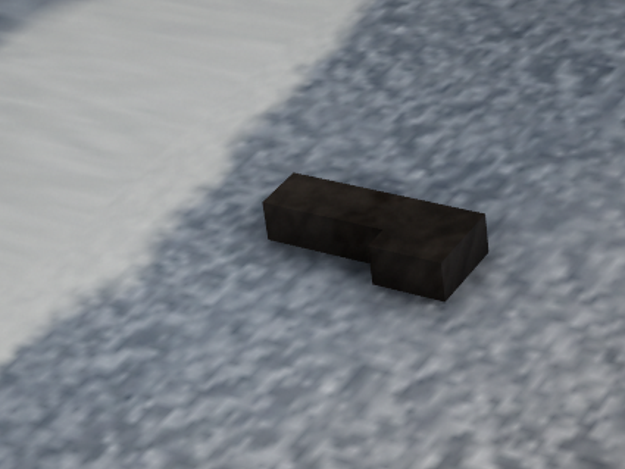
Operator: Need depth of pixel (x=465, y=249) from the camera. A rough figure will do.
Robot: ~0.40 m.
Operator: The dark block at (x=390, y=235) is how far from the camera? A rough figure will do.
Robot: ~0.40 m.
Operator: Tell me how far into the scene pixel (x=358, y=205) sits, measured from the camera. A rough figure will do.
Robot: ~0.41 m.
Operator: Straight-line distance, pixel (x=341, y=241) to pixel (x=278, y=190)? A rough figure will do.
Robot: ~0.02 m.
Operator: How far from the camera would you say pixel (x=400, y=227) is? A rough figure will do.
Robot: ~0.40 m.
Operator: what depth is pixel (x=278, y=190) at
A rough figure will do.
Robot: ~0.42 m.
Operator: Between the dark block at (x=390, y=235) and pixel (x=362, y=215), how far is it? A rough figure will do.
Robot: ~0.01 m.
